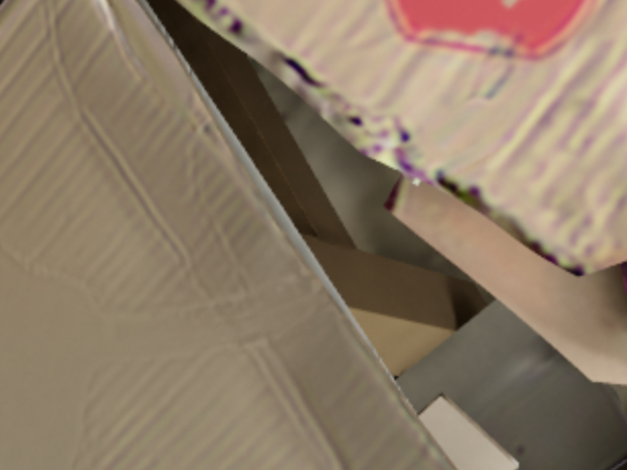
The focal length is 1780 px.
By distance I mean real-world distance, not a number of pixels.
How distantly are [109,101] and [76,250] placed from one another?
4.4 cm

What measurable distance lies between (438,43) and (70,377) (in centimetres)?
14.2

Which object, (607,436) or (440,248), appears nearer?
(440,248)

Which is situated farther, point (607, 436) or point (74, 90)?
point (607, 436)

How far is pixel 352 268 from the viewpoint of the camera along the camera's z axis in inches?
31.65

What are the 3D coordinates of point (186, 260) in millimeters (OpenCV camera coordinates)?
(-35, 7, 498)

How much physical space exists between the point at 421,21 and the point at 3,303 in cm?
15.1

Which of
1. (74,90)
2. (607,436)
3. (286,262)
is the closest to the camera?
(286,262)

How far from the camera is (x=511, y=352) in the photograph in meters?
0.856

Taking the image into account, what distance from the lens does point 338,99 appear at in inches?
19.36

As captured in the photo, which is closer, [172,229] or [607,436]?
[172,229]

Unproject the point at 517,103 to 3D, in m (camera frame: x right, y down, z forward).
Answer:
(0.056, -0.036, 0.483)

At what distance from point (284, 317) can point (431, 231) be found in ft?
0.229

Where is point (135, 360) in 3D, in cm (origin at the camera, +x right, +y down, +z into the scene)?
(-5.0, 3.5, 50.5)

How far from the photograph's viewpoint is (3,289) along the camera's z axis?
53.2 centimetres

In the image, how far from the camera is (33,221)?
1.731ft

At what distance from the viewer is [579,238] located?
0.487m

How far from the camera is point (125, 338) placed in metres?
0.508

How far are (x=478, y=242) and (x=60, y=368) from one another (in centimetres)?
12.8

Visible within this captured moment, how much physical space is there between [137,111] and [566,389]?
0.388m

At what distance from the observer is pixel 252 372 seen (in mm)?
485

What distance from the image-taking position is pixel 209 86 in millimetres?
865

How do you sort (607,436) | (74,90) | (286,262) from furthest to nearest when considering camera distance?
(607,436) → (74,90) → (286,262)
